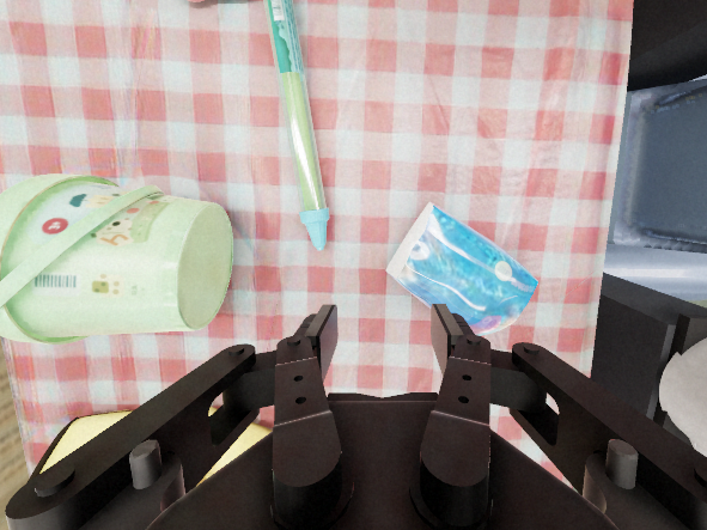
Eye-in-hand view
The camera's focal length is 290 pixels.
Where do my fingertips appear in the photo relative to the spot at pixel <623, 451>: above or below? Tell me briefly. The fingertips appear above the spot at pixel <623, 451> in the photo.
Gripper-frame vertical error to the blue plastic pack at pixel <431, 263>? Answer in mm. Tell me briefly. 2 millimeters up relative to the gripper axis.
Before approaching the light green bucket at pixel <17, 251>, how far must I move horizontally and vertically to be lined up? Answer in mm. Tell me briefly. You'd go 249 millimeters to the left and 28 millimeters up.
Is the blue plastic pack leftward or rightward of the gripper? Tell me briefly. Right, no doubt.
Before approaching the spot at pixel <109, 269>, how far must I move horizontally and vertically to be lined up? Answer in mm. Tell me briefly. Move 197 millimeters to the left and 13 millimeters up.
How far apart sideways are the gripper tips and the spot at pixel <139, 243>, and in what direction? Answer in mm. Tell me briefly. Estimate: 182 millimeters to the left.
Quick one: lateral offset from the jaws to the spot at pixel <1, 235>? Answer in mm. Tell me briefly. Should be 253 millimeters to the left.
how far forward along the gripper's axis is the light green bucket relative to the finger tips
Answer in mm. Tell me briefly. Something like 49 millimeters.
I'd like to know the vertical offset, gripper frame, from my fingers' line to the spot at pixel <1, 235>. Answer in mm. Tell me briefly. Roughly 40 millimeters up.
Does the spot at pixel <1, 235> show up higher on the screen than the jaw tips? Yes.
